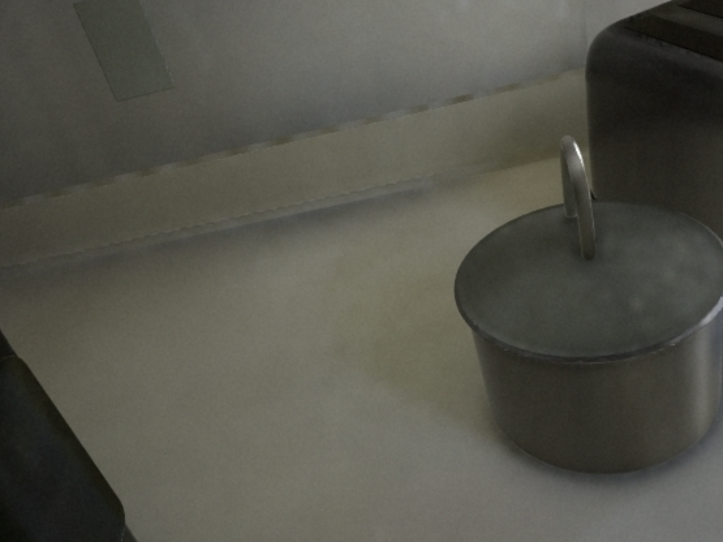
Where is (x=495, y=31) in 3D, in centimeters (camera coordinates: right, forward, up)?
(14.3, 82.9, 25.4)

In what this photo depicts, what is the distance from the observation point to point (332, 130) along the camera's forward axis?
881mm

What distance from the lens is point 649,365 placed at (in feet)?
1.498

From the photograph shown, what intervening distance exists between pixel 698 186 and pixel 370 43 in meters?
0.396

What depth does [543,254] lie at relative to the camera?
502 millimetres

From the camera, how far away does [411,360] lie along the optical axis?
0.658 m

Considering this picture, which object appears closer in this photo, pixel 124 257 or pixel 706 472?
pixel 706 472

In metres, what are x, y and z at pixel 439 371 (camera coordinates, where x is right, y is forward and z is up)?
(0.064, 0.638, -0.082)

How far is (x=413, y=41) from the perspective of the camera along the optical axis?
0.836 metres

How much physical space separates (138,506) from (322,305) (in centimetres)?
25.0

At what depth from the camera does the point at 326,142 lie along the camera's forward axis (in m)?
0.885

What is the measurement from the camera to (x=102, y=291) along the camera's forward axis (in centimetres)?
88.0

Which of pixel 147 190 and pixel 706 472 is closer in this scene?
pixel 706 472

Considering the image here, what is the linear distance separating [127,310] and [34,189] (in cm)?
23.2

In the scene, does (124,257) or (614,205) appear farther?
(124,257)

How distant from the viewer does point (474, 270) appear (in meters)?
0.538

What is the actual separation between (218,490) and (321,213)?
15.45 inches
